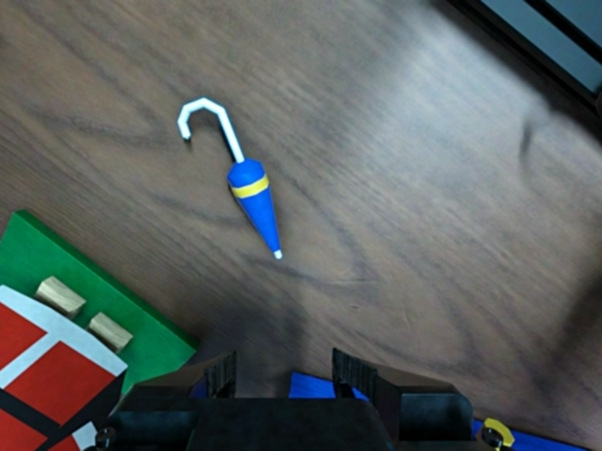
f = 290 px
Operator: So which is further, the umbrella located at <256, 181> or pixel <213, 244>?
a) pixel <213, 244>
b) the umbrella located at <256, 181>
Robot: a
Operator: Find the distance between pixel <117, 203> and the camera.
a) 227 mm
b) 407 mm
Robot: a
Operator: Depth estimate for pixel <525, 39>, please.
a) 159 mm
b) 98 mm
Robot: a
